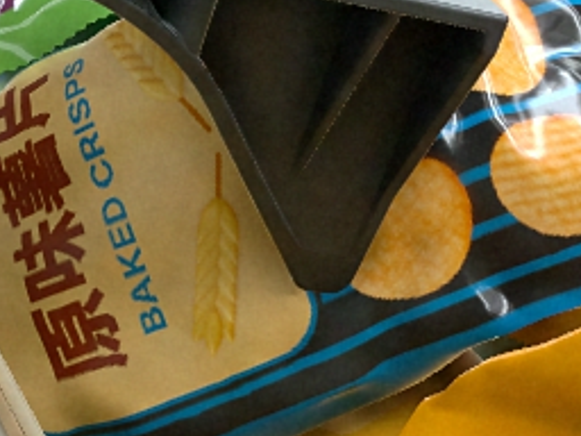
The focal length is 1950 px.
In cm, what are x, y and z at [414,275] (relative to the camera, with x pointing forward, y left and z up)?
(43.8, -2.8, -1.3)

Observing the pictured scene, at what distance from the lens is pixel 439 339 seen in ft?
1.44

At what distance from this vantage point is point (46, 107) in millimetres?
452

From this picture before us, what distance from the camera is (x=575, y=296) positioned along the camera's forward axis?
439mm

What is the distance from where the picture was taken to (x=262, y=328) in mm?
437

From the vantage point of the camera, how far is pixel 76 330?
0.44 metres

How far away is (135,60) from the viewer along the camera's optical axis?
44.5cm

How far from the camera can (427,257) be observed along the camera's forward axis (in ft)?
1.44

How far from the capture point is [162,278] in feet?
1.45

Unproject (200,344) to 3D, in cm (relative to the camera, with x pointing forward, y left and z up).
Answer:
(44.0, 2.0, -2.8)

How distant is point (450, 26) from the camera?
1.333 feet

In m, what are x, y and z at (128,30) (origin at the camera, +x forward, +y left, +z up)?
(0.448, 0.037, 0.043)
